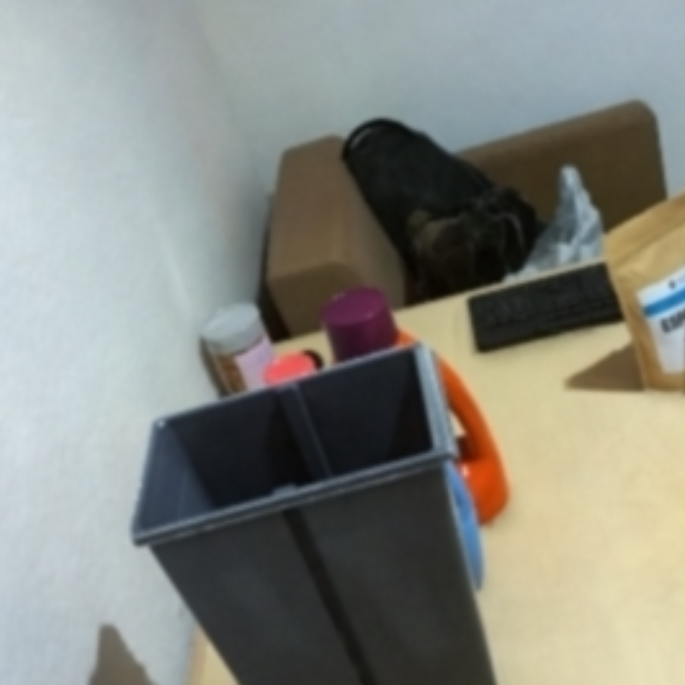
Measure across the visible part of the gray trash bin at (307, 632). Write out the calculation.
True size ≈ 21.0 cm
Opposite edges: (191, 612), (468, 551)
Apparent size = √((468 - 191)² + (612 - 551)²) = 284 px
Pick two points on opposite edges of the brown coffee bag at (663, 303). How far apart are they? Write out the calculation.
True size ≈ 22.6 cm
Opposite edges: (657, 203), (669, 391)
Apparent size = √((669 - 657)² + (391 - 203)²) = 188 px
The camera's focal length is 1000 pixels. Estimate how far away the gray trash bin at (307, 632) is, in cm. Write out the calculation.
Distance = focal length × true size / apparent size = 1000 × 21.0 / 284 = 73.9 cm
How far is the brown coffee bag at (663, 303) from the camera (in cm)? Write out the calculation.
Distance = focal length × true size / apparent size = 1000 × 22.6 / 188 = 120.2 cm
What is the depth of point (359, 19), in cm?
204.6
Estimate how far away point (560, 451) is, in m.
1.169
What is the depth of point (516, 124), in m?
2.163
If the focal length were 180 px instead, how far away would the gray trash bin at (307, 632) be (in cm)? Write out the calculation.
Distance = focal length × true size / apparent size = 180 × 21.0 / 284 = 13.3 cm
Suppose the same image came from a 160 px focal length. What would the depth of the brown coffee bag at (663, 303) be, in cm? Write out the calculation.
Distance = focal length × true size / apparent size = 160 × 22.6 / 188 = 19.2 cm
